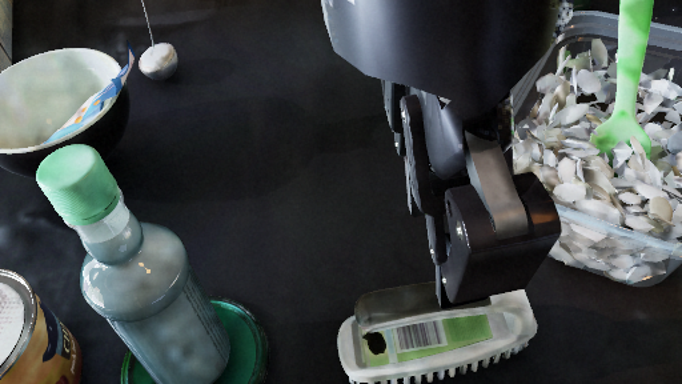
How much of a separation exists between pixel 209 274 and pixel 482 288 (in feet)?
0.81

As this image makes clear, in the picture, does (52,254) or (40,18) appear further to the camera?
(40,18)

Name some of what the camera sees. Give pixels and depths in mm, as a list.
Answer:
- bottle (116, 267): 278 mm
- white scrub brush (496, 326): 333 mm
- whitish flake (570, 111): 416 mm

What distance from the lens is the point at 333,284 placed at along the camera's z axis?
1.300 ft

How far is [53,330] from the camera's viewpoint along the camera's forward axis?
1.158 ft

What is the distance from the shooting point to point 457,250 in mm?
186

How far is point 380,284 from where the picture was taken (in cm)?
39.2

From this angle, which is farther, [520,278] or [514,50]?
[520,278]

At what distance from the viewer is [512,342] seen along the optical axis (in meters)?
0.33

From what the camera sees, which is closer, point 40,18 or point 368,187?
point 368,187

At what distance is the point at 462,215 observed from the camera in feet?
0.57

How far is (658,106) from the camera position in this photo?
0.43 metres

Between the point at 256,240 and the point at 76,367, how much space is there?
0.438 feet

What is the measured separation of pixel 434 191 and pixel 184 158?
312mm

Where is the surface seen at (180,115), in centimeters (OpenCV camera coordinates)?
(-13.4, -6.4, 52.6)

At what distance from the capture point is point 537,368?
344 millimetres

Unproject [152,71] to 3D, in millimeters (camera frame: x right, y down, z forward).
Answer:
(-162, -104, 540)

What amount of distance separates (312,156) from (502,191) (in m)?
0.31
